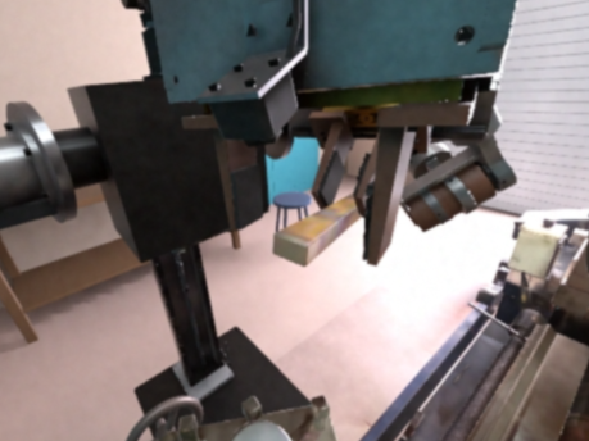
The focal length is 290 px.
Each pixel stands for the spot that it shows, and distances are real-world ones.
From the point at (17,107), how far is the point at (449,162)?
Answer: Approximately 602 mm
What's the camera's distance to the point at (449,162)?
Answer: Approximately 478 mm
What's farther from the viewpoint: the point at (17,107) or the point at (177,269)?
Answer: The point at (177,269)
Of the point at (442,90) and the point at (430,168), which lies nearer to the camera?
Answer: The point at (442,90)
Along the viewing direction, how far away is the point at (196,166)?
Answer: Approximately 486 mm
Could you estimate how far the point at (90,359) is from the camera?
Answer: Approximately 1544 mm
